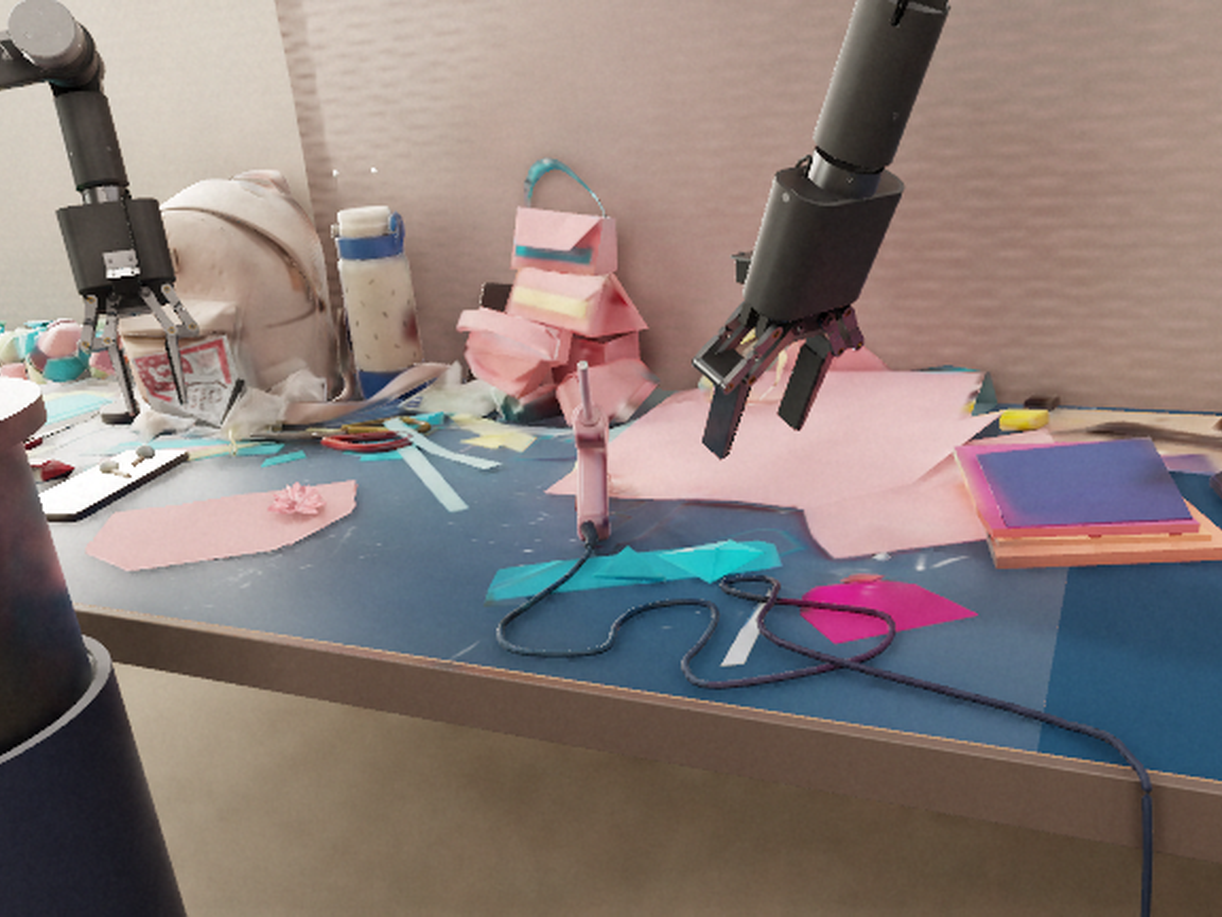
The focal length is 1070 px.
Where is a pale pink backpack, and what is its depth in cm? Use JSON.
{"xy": [225, 268], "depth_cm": 118.9}
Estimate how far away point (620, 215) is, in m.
1.16
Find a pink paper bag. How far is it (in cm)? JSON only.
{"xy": [567, 298], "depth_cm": 111.1}
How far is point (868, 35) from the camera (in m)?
0.56
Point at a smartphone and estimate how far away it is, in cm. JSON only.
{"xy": [75, 502], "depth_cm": 96.5}
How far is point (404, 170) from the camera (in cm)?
125.6
